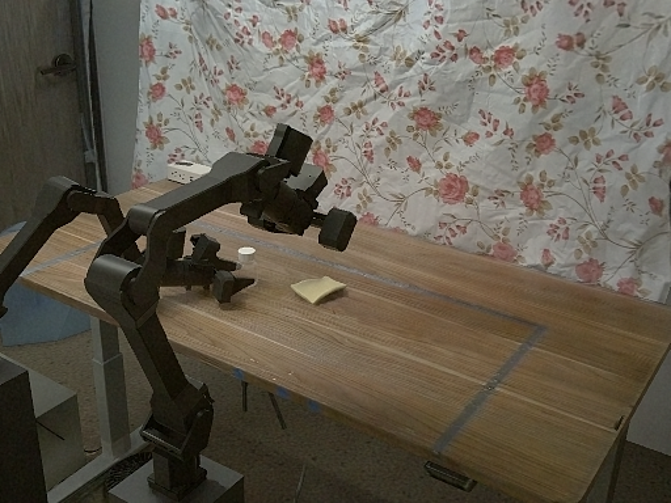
Question: What is the true 3D distance from the yellow sponge at (303,290) to the point at (446,313) (m)? Round it.
Answer: About 0.3 m apart.

Question: Compute the norm of the vector from the point at (185,58) to the point at (611,322). I need it in m. Round it.
Answer: Around 1.4 m, point to point.

Question: distance from the point at (468,405) to the point at (502,136) (m)? Round it.
Answer: roughly 0.7 m

Question: How far off is the yellow sponge at (303,290) from whoever took this picture (m)? Round it.
Answer: Looks like 1.7 m.

Question: Who is nearer to the camera, the point at (185,58) or the point at (446,313)?
Answer: That would be the point at (446,313).

Question: Please tell me the depth of the point at (502,136) as seen from the camera. I need it in m. Round it.
Answer: That's 1.9 m.

Question: How far does the point at (468,405) lie from the point of view of this shot (m)? Round it.
Answer: Roughly 1.4 m.

Question: I need to know if the point at (355,132) is closer than 0.85 m to the camera. Write 1 for yes and 0 for no.
Answer: 0

